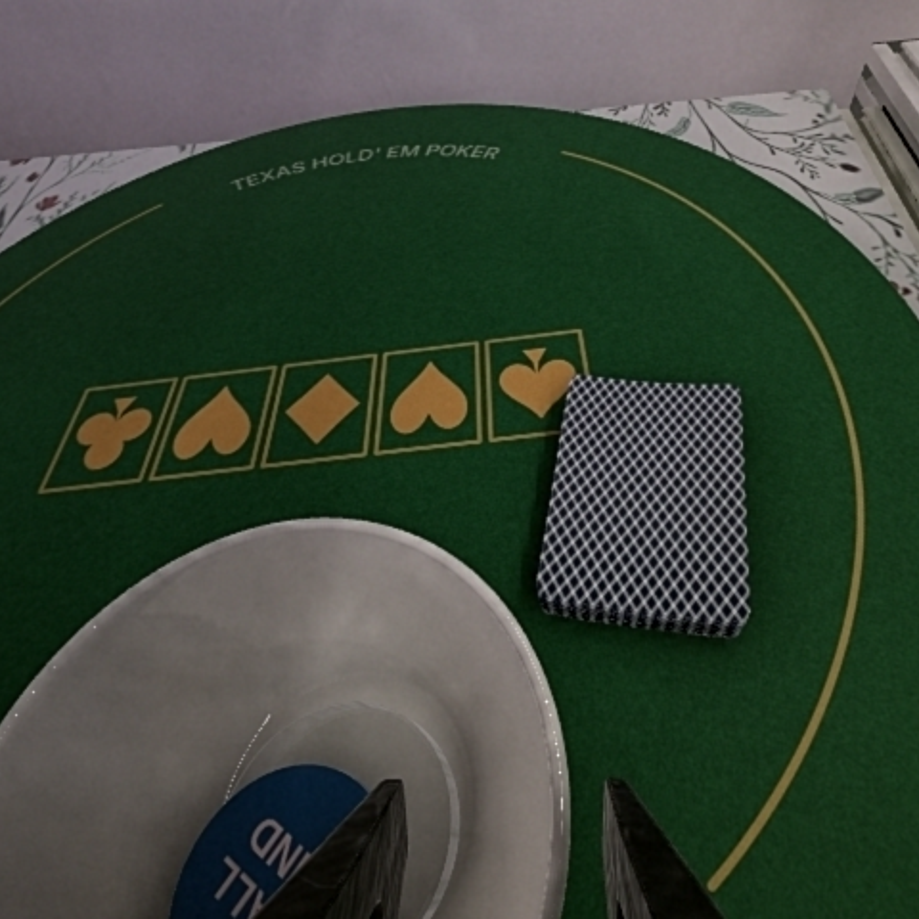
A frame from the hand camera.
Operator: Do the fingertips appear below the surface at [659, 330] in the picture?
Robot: Yes
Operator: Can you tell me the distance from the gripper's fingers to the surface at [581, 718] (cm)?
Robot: 7.9 cm
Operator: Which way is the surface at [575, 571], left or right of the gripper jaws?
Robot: Right
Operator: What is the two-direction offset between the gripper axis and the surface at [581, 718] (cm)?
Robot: Right 1.8 cm, down 3.8 cm
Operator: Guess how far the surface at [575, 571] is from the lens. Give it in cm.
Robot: 17.0 cm
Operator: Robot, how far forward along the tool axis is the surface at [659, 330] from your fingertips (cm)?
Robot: 17.7 cm
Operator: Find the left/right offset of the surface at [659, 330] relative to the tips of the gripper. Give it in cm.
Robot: Right 5.8 cm
